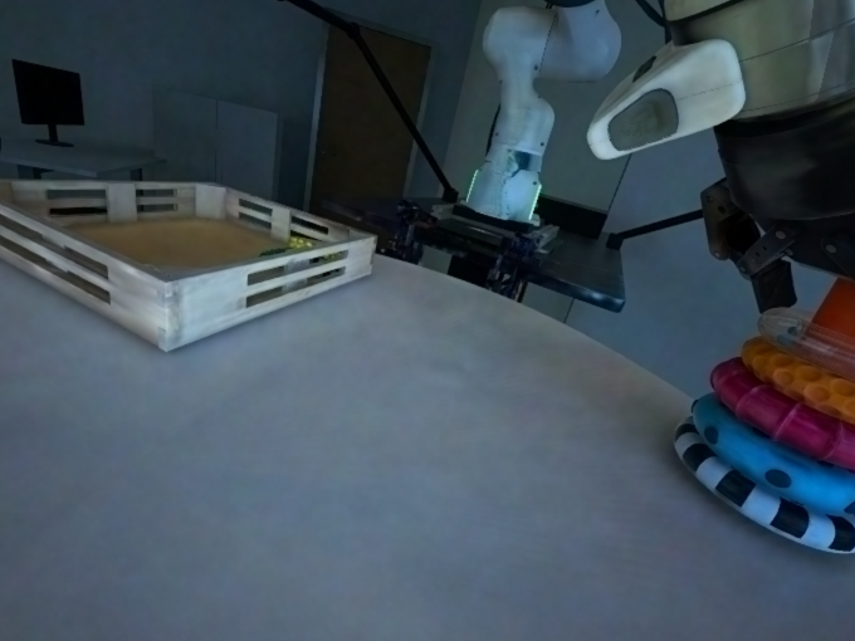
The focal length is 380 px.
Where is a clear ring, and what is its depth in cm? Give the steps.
Position in the image: (811, 350)
Edges: (821, 368), (837, 333)
Apparent span = √((837 − 821)² + (368 − 333)²) = 38 px
True span ≈ 2.1 cm
Distance from the camera = focal length × true span / apparent span = 380 × 2.1 / 38 = 21.0 cm
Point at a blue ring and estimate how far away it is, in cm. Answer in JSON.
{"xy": [786, 475], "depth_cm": 21.6}
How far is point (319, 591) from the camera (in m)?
0.152
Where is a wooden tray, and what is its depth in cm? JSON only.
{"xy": [179, 303], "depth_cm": 26.5}
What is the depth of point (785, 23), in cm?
13.2
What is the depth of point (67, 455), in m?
0.182
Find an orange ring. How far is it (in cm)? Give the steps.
Position in the image: (853, 395)
Edges: (812, 407), (827, 370)
Apparent span = √((827 − 812)² + (407 − 370)²) = 40 px
True span ≈ 2.2 cm
Distance from the camera = focal length × true span / apparent span = 380 × 2.2 / 40 = 20.9 cm
